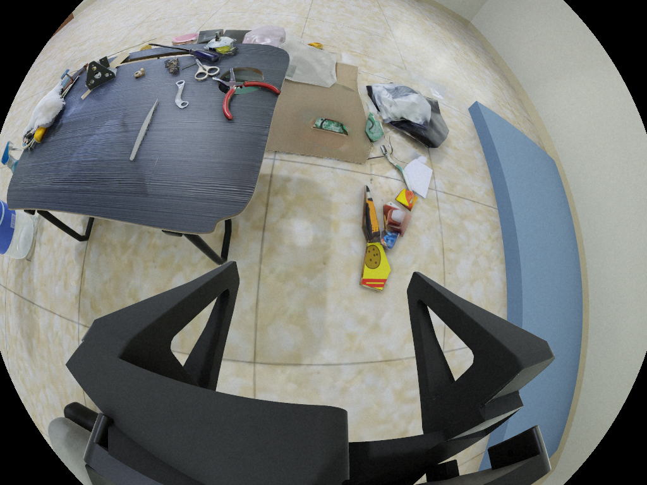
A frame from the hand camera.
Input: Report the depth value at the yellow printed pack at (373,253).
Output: 546 millimeters
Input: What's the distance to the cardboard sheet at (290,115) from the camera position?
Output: 602 millimeters
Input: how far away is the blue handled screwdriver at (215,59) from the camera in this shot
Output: 292 millimeters
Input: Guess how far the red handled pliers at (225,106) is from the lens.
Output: 274 millimeters
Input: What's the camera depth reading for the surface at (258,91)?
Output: 302 millimeters
